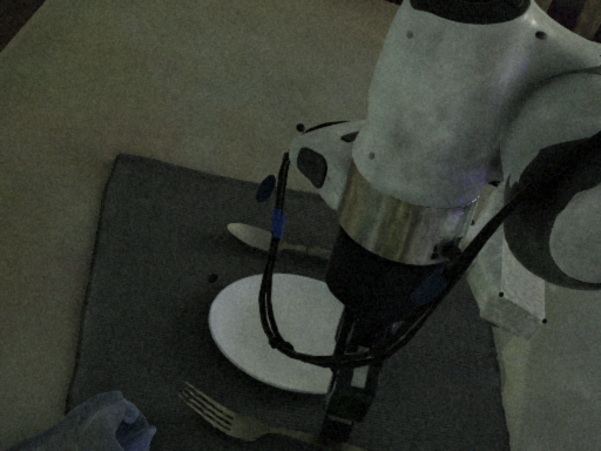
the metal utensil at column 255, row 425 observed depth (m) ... 1.19
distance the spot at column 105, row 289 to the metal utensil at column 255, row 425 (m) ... 0.18
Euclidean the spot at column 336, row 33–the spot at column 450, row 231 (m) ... 0.70
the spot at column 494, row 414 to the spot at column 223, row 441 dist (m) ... 0.22
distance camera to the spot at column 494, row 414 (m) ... 1.27
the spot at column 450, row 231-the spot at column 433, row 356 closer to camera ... spot at column 450, row 231
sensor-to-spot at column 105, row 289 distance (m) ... 1.29
